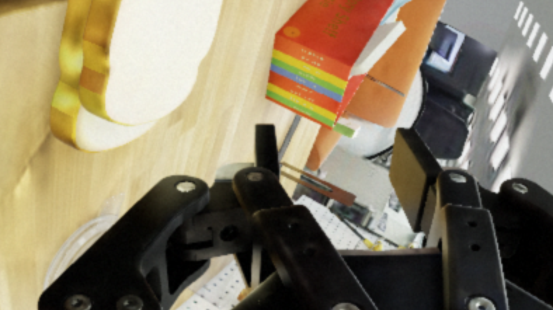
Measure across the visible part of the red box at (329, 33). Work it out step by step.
Actual size ≈ 9.4 cm
Edges: (290, 17), (363, 48)
Size in pixels = √((363 - 290)² + (48 - 17)²) = 79 px
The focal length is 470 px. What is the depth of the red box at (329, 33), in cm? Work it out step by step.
Distance = focal length · actual size / size in pixels = 470 · 9.4 / 79 = 55.9 cm
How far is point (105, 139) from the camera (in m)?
0.28
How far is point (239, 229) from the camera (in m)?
0.12
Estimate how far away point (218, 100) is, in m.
0.46
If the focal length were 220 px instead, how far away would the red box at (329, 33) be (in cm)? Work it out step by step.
Distance = focal length · actual size / size in pixels = 220 · 9.4 / 79 = 26.2 cm
